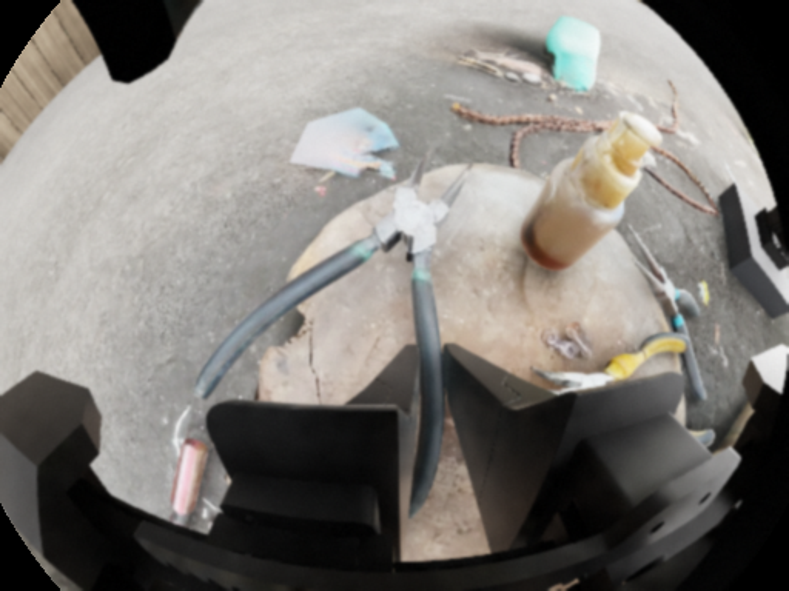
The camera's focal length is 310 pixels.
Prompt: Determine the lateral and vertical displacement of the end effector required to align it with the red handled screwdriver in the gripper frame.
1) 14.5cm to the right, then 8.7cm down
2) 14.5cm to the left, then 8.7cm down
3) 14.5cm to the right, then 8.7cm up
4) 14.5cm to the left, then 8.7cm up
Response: 2

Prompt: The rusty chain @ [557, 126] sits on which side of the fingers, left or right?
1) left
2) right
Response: 2

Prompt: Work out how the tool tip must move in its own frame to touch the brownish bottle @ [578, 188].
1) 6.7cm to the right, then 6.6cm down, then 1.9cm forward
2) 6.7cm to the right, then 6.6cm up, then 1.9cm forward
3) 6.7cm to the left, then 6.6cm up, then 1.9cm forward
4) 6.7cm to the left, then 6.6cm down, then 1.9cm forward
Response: 2

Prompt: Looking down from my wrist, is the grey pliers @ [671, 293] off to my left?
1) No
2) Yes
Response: 1

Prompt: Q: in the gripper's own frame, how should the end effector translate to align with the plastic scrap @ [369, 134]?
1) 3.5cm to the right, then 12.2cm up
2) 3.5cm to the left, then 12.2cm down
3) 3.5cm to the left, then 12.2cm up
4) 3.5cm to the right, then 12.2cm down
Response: 3

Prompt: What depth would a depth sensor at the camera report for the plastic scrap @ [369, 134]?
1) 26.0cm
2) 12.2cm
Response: 1

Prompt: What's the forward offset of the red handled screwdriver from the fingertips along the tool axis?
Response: 1.9cm.

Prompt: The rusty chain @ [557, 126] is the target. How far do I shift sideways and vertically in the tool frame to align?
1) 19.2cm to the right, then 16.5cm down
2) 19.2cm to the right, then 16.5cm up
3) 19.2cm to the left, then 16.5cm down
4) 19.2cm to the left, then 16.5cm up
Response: 2

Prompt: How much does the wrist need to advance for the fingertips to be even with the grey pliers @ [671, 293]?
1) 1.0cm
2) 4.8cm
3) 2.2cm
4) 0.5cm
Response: 2

